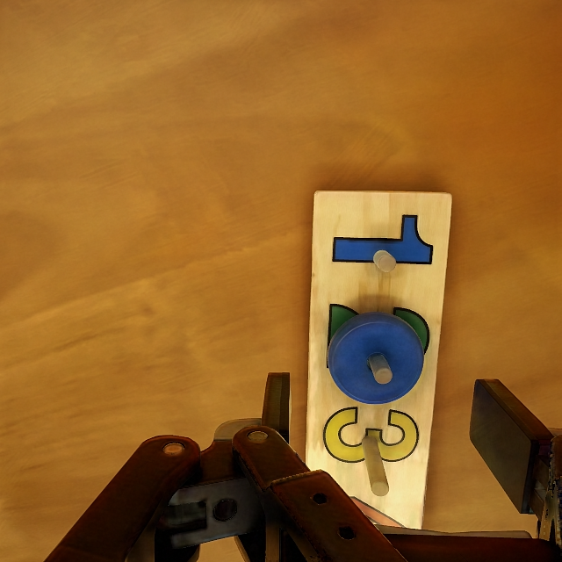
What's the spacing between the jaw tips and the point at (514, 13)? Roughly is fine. Around 6 inches to the point at (514, 13).
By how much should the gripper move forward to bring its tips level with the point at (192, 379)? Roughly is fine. Roughly 2 inches ahead of the tips.
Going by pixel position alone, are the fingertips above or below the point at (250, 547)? The fingertips appear above the point at (250, 547) in the picture.
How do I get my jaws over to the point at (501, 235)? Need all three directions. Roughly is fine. Approximately 2 inches right, 2 inches up and 2 inches forward.
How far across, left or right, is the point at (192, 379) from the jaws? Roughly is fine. Should be 3 inches left.
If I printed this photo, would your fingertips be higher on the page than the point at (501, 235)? No.
